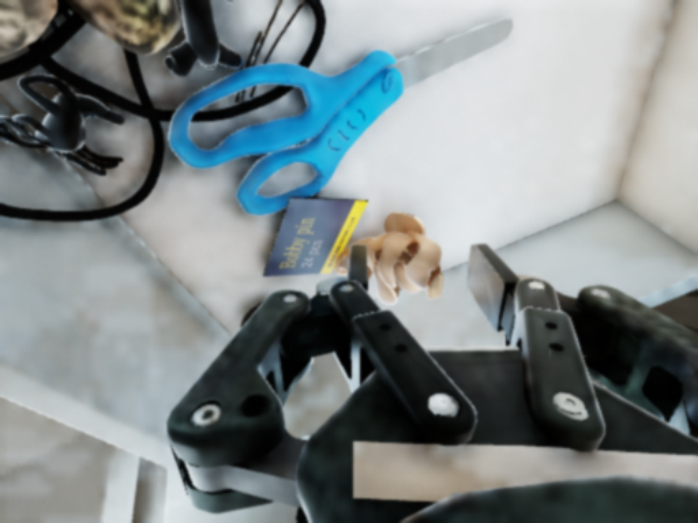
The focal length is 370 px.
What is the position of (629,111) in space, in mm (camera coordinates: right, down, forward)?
(146, -78, 194)

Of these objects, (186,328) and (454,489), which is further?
(186,328)

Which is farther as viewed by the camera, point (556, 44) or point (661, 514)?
point (556, 44)

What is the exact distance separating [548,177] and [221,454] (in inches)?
8.32

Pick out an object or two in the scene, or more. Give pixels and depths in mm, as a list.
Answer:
- tan clip [382,262]: 174 mm
- hair tie [105,94]: 121 mm

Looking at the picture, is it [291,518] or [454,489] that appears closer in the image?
[454,489]

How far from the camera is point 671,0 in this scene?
0.526ft

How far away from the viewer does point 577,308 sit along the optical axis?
12.1cm

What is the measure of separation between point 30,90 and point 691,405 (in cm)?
19.7

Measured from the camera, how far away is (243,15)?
0.406 ft

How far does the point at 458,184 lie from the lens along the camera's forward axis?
19.6 cm

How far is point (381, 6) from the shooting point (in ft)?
0.43

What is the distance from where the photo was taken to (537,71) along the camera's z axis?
16.5 centimetres

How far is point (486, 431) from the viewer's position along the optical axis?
0.245ft

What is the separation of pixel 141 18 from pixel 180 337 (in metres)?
0.14

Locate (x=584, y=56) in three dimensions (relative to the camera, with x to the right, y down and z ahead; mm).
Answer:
(105, -92, 167)

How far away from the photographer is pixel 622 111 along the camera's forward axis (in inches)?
7.59

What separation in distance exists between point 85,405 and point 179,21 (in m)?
0.12
